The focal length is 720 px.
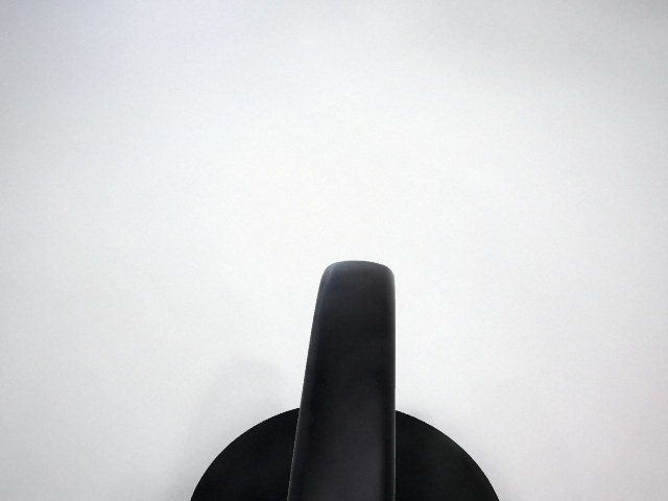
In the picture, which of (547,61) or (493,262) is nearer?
(493,262)

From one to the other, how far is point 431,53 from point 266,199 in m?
0.199

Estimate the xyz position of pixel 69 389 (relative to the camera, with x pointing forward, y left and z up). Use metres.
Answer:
(0.212, 0.079, -0.041)

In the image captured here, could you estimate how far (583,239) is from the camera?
0.917ft

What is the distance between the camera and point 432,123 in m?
0.364

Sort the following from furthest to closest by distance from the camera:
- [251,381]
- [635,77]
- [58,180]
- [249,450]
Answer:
[635,77]
[58,180]
[251,381]
[249,450]

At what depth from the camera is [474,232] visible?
0.929ft

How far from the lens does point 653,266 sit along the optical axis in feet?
0.871

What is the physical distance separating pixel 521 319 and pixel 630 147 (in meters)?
0.150

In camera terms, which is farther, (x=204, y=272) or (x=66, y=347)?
(x=204, y=272)

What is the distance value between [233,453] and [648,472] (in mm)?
110

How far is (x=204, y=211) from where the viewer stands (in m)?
0.294

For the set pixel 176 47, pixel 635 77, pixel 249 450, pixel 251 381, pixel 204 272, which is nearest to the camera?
pixel 249 450

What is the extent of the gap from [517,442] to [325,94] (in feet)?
0.809

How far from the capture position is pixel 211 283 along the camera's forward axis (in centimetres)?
25.5

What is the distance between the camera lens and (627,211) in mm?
297

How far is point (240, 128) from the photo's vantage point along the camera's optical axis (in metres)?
0.358

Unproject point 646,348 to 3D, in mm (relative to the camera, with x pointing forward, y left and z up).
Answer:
(229, -100, -31)

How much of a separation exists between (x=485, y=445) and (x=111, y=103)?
27.8cm

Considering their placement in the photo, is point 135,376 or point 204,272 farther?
point 204,272

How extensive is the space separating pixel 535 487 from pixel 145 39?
0.385 meters

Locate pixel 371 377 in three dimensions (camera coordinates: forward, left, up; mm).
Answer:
(123, -6, -22)

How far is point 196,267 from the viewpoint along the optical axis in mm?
262
